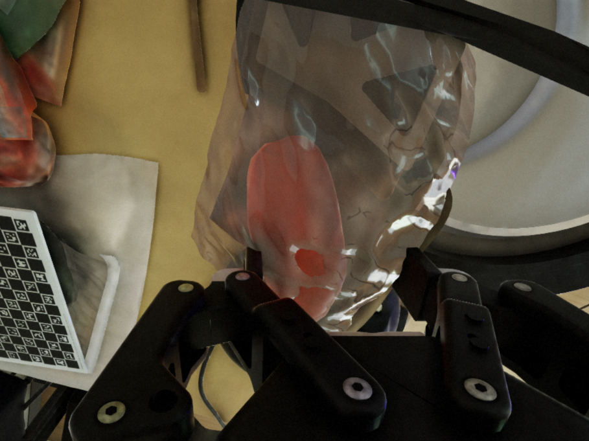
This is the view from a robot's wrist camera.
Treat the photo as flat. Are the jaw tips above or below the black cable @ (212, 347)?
above
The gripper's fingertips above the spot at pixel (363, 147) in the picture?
no
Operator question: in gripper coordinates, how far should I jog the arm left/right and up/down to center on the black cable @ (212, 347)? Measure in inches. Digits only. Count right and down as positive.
(-3.8, 11.9)
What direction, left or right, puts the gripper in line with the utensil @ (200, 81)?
left
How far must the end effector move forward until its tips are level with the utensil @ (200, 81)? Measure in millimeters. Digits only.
287
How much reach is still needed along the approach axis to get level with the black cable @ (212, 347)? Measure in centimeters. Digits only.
27.9
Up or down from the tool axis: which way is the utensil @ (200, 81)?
up
